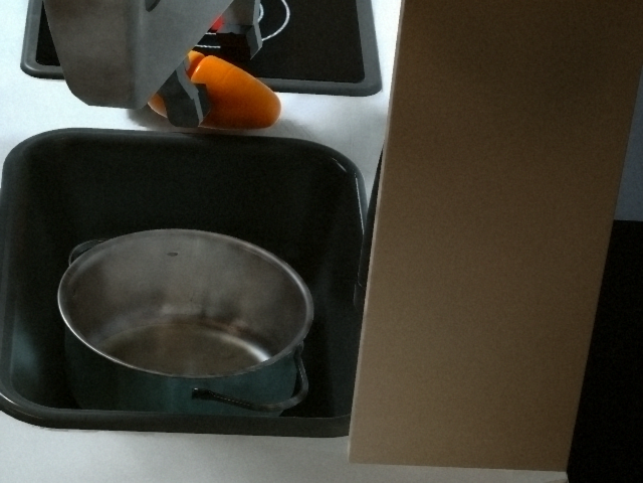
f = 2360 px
Does point (638, 254) or the silver metal pot at (230, 310) sit farther from the camera?
=> point (638, 254)
Is the camera closer to point (140, 323) than to point (452, 380)?
=> no
distance from camera to point (194, 272) (mm)?
=> 1166
How far away does point (355, 245) sit from the point where this was shot (mm)?
=> 1138
Range to point (621, 441) (mm)?
=> 1934
What's the distance to point (344, 449) from the camera position (mm)?
=> 1010
What is the true 3D distance from the silver metal pot at (230, 310) to point (621, 441) (mm)?
=> 825
